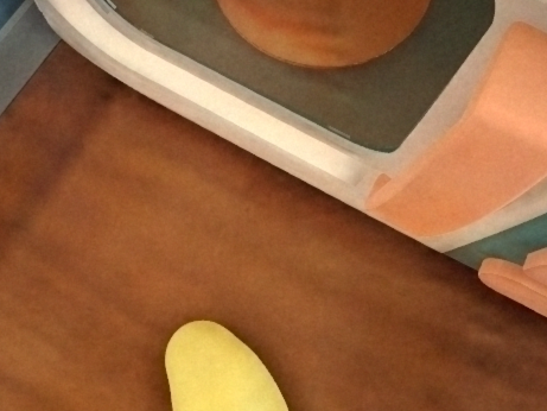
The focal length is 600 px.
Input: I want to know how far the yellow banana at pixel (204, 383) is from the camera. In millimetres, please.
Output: Approximately 179mm
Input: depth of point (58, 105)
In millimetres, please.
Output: Approximately 225mm
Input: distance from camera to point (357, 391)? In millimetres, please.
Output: Approximately 207mm
